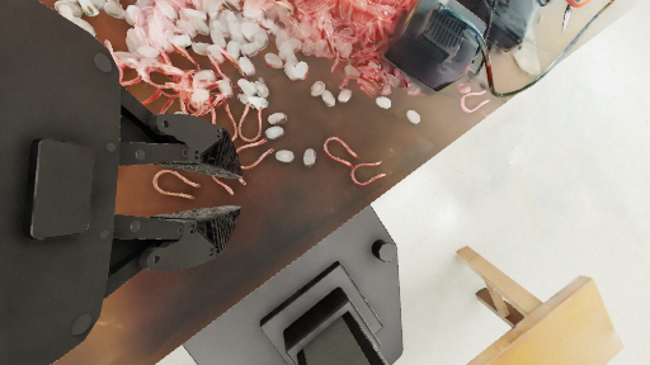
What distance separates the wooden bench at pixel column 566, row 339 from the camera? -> 658 millimeters
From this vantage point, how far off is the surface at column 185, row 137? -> 117 millimeters
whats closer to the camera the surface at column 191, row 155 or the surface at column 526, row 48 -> the surface at column 191, row 155
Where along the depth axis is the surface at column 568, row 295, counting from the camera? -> 673 millimeters
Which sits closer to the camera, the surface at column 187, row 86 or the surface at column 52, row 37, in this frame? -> the surface at column 52, row 37
